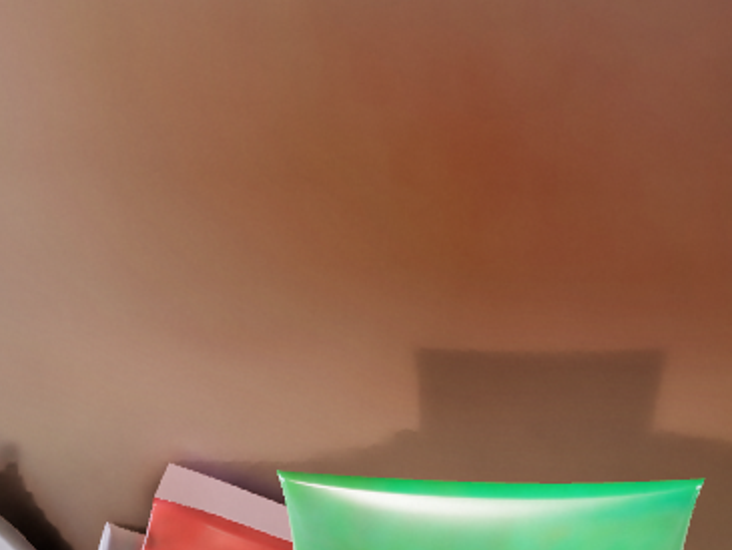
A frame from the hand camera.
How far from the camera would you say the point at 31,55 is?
About 16.0 cm
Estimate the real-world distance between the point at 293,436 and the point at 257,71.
About 8.1 cm
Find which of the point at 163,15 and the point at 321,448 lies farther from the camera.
The point at 321,448
